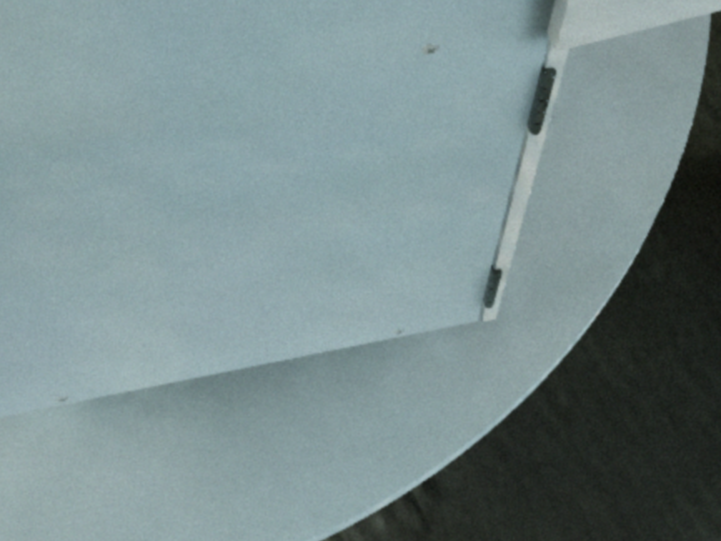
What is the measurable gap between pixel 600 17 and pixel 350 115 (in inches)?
4.29

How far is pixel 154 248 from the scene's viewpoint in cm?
63.1

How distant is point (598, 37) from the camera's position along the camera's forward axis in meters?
0.531

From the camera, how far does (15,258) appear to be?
0.611 metres

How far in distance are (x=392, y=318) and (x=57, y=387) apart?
18.6 cm

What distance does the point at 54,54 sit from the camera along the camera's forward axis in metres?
0.485

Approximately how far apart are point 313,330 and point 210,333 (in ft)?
0.197

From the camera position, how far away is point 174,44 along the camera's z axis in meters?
0.494

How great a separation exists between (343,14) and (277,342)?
29.8cm

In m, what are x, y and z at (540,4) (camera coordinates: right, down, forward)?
(0.068, -0.099, 0.519)

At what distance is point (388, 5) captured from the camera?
1.642ft

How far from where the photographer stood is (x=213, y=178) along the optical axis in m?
0.585

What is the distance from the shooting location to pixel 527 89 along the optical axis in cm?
57.3

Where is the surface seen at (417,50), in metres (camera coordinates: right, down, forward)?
(0.022, -0.083, 0.530)

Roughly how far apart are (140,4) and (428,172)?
18.8 centimetres

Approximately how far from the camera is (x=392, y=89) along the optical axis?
551mm

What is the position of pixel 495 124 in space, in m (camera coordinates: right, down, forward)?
(0.059, -0.063, 0.594)
